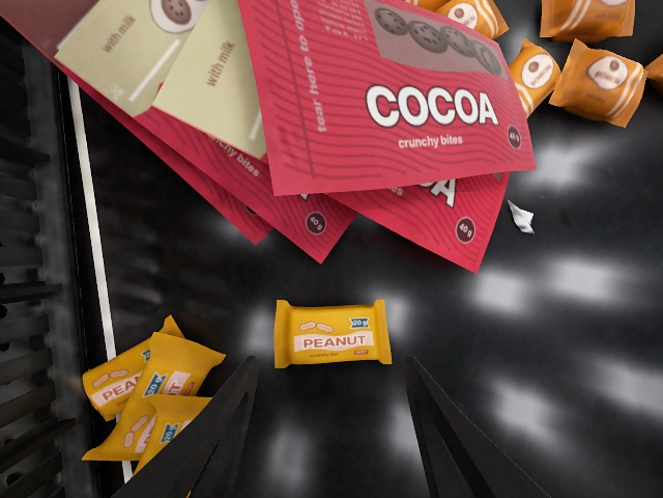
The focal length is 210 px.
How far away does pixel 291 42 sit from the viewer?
77mm

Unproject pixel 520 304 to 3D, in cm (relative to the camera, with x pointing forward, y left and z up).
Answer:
(14.2, -13.0, -3.8)

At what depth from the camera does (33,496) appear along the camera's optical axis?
126mm

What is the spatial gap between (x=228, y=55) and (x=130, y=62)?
5.6cm

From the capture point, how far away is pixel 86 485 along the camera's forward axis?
12.7 cm

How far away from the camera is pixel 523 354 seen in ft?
0.463

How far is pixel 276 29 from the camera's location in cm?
7.5

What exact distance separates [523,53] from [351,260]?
0.558 ft

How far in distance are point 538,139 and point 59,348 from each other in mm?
347

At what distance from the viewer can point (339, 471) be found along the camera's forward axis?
0.138 meters

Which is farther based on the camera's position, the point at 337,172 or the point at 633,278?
the point at 633,278

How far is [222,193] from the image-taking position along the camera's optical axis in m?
0.129

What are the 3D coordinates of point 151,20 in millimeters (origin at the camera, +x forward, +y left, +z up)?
(95, 82, 104)

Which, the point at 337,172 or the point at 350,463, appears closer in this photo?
the point at 337,172

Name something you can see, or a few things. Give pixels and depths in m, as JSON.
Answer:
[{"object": "yellow snack packet", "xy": [304, 337], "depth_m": 0.128}, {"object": "white paper scrap", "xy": [523, 224], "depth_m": 0.141}, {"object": "red pouch", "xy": [349, 98], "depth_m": 0.085}, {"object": "orange snack", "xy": [579, 89], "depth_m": 0.131}]

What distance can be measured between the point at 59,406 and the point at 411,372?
0.212 m

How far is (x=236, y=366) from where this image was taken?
0.141m
